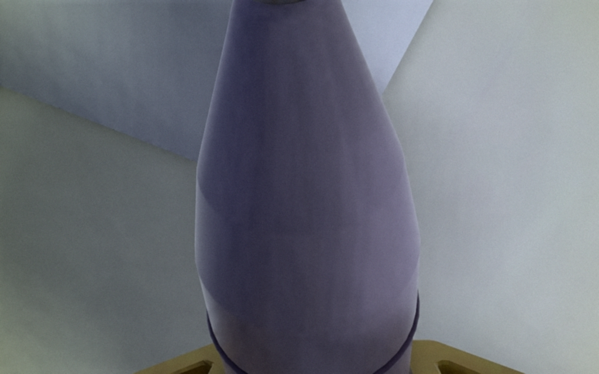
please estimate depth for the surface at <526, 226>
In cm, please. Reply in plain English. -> The surface at <526, 226> appears at a camera distance of 17.0 centimetres.
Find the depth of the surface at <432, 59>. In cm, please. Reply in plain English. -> The camera is separated from the surface at <432, 59> by 15.1 centimetres.
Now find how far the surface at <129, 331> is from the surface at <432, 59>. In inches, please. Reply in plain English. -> The surface at <432, 59> and the surface at <129, 331> are 4.2 inches apart.
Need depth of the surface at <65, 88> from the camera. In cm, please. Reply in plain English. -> The surface at <65, 88> appears at a camera distance of 14.3 centimetres.
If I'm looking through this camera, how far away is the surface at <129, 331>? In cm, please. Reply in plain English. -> The camera is separated from the surface at <129, 331> by 17.1 centimetres.
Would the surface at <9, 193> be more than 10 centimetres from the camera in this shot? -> Yep
